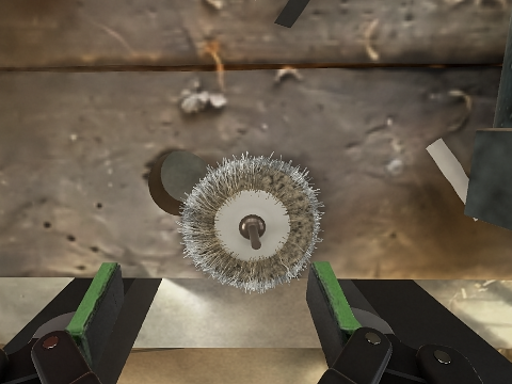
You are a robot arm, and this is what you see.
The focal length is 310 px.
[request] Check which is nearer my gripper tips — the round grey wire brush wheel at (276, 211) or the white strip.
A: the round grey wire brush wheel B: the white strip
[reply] A: the round grey wire brush wheel
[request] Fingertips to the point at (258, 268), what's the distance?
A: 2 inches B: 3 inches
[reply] B: 3 inches
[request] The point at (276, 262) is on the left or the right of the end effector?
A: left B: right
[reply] B: right
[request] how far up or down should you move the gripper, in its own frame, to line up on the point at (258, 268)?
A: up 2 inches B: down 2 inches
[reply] B: down 2 inches
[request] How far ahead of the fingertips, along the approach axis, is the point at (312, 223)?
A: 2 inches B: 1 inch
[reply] A: 2 inches
